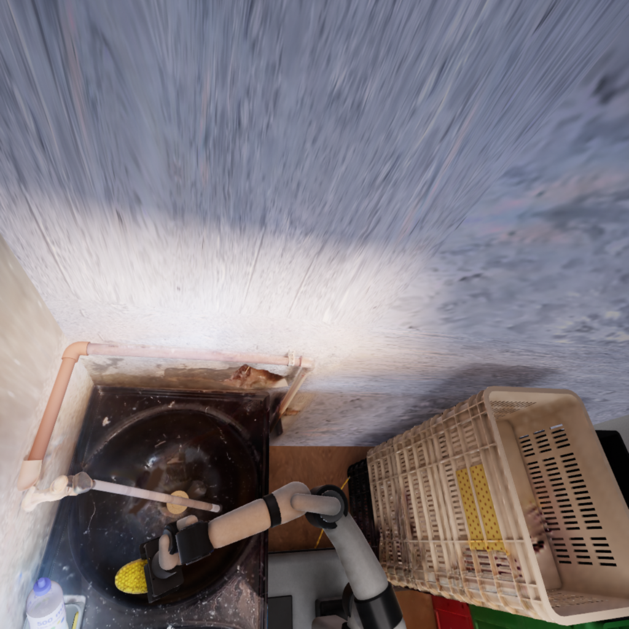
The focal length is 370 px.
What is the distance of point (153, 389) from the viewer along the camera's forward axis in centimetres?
110.4

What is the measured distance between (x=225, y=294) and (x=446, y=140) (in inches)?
18.06

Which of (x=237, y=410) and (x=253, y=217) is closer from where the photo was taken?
(x=253, y=217)

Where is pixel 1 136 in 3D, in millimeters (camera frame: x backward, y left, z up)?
(-423, 354, 202)

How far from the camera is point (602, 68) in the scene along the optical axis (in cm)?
39.2

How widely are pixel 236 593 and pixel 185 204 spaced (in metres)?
0.940

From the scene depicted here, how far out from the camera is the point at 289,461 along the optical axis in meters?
1.903

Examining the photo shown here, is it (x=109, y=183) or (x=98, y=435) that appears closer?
(x=109, y=183)

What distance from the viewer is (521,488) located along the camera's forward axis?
1.207 m

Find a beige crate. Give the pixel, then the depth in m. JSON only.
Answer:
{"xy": [497, 492], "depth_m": 0.947}

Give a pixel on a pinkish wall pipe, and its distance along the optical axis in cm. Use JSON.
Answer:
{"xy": [273, 358], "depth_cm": 94.2}

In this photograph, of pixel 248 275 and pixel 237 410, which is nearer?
pixel 248 275

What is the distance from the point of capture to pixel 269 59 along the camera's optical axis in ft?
1.210

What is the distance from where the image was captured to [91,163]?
0.459m

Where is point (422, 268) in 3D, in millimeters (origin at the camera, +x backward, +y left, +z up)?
(-680, -196, 83)

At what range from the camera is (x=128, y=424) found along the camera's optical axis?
1060 mm

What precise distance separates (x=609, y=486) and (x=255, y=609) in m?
0.967

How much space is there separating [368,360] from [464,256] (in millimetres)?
451

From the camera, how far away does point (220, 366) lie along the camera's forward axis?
1011mm
